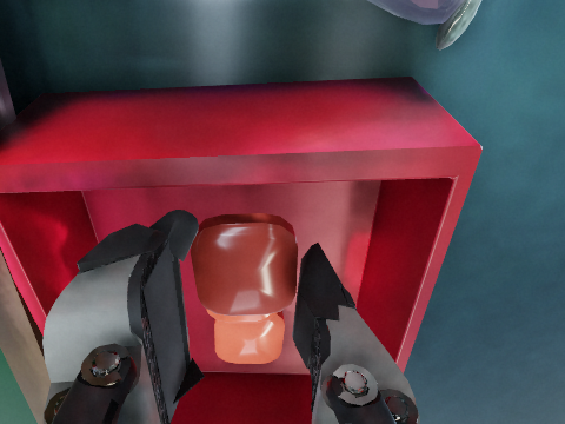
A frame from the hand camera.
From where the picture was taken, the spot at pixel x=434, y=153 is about 10 cm away.
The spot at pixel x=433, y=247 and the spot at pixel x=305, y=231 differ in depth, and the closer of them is the spot at pixel x=433, y=247.
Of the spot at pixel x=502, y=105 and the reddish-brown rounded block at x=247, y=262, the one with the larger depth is the spot at pixel x=502, y=105.
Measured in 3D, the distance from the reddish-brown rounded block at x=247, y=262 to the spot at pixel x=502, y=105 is 10 cm.
